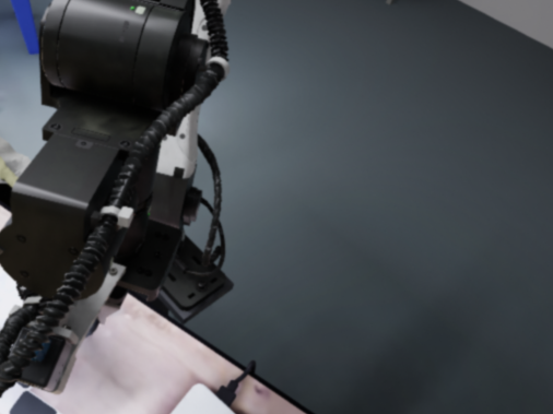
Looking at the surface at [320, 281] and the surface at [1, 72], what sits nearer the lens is the surface at [320, 281].
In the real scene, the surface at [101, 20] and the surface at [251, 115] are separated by one hundred seventy-four centimetres, point to point.
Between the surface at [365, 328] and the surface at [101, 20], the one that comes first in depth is the surface at [101, 20].
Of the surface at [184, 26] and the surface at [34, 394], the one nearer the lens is the surface at [184, 26].
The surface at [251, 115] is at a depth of one hundred ninety-eight centimetres.
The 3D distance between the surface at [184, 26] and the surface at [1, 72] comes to one hundred eighty-five centimetres.
